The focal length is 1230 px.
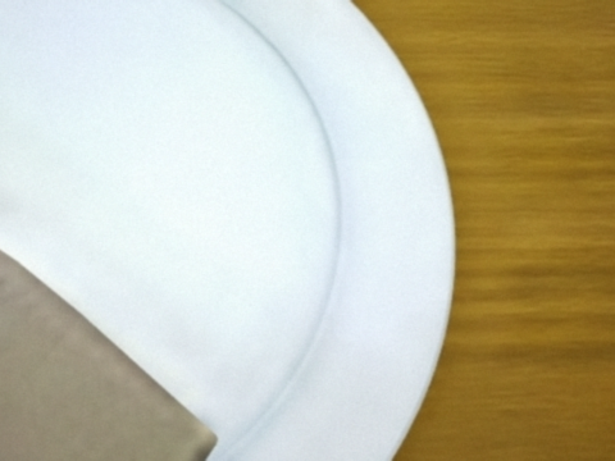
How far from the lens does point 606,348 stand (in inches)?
9.83

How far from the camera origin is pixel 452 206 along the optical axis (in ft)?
0.865

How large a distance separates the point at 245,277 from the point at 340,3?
0.079 meters

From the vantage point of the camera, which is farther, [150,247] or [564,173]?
[564,173]

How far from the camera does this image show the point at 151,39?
266mm

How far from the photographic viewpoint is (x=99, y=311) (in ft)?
0.768

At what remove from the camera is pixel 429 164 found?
0.869ft

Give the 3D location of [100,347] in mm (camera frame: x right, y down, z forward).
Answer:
(-38, 22, 228)

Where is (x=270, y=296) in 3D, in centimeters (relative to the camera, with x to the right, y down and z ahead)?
(-0.7, 1.3, 23.8)

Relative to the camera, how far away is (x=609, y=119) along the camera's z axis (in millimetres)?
277

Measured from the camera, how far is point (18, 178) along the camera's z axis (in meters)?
0.248

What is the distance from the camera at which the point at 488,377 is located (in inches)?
9.66

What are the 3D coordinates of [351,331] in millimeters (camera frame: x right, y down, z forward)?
(9, 20, 244)

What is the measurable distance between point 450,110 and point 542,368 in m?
0.063

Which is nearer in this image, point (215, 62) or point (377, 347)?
point (377, 347)

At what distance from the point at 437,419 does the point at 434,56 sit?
3.45 inches

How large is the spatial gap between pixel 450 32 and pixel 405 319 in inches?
3.00

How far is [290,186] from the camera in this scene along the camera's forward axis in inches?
9.85

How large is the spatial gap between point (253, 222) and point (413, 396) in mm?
47

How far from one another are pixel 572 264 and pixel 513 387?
31 mm
